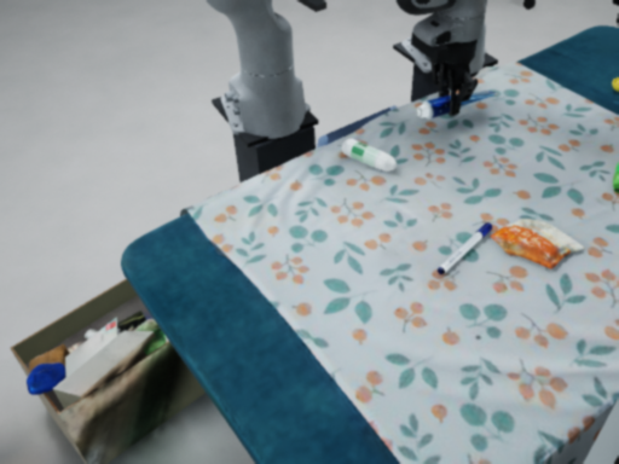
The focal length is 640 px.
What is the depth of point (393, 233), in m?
1.131
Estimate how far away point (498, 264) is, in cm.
106.8
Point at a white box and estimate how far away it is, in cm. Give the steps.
Position in the image: (91, 365)
Endpoints: (53, 389), (138, 331)
Apparent size = √((138 - 53)² + (389 - 331)²) = 103 px
True size ≈ 22.0 cm
Distance = focal length · true size / apparent size = 640 · 22.0 / 103 = 136.7 cm
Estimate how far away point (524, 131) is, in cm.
134.4
